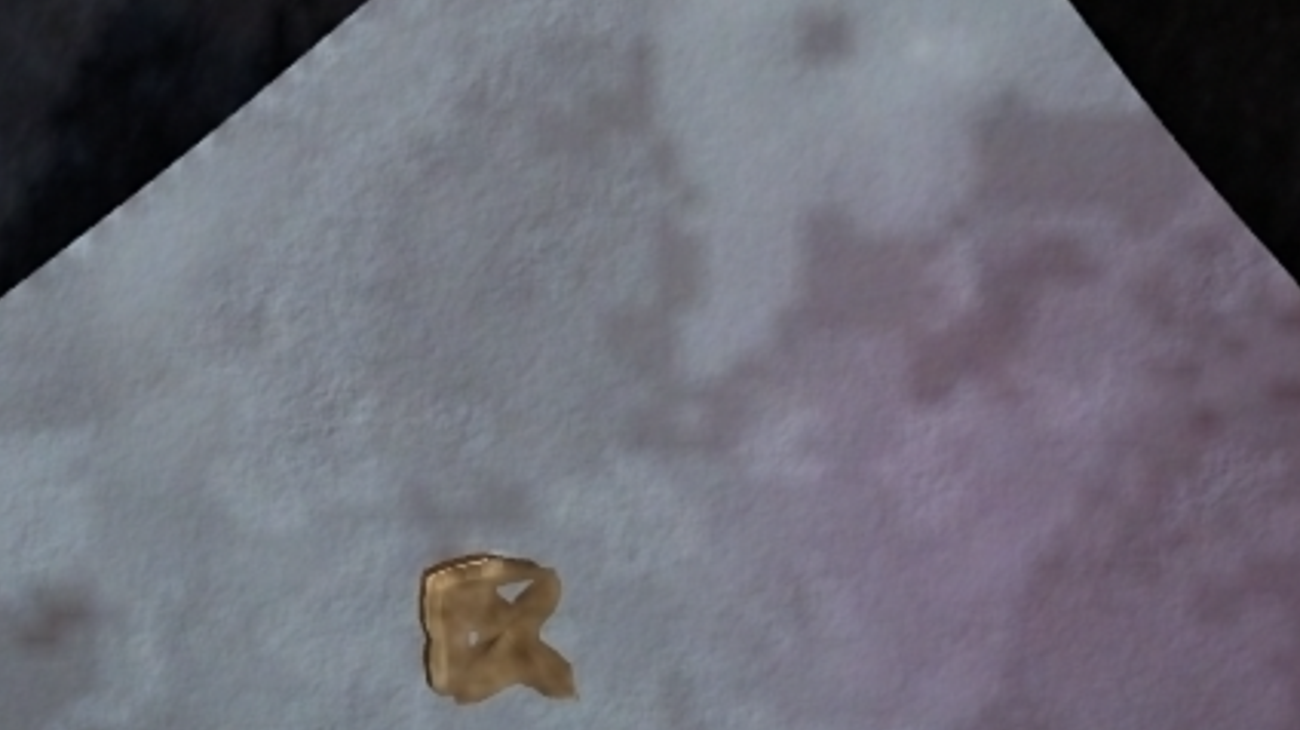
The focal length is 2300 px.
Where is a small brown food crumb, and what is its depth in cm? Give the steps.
Location: (452, 673)
Endpoints: (493, 555), (501, 690)
Size in pixels = sqrt((501 - 493)^2 + (690 - 555)^2) = 135 px
Actual size ≈ 1.5 cm
Depth = focal length * actual size / size in pixels = 2300 * 1.5 / 135 = 25.6 cm
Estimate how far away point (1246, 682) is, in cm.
24.7
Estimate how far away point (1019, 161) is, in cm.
24.6
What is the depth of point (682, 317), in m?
0.244
